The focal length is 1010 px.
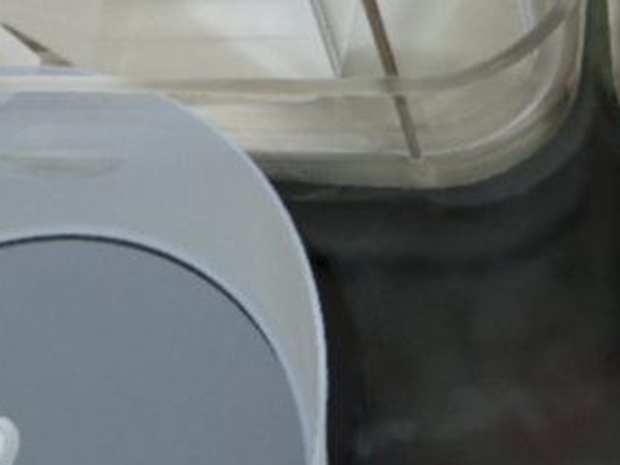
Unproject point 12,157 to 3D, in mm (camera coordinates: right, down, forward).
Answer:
(-104, -27, 357)

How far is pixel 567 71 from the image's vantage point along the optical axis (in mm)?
310

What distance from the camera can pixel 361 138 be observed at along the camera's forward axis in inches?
13.04

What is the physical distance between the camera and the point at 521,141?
1.006 feet

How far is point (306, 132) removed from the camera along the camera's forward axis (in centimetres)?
33.9

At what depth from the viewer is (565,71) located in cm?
31.0

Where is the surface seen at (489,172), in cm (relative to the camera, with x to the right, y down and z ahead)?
(5.5, -1.9, 31.3)

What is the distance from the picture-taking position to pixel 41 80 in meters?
0.312

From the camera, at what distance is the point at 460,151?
30.7 cm

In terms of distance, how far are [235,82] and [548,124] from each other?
9.7cm

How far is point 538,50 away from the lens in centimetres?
32.8

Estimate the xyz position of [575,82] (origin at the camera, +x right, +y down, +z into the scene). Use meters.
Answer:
(0.082, -0.047, 0.315)

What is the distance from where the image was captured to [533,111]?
0.307 metres
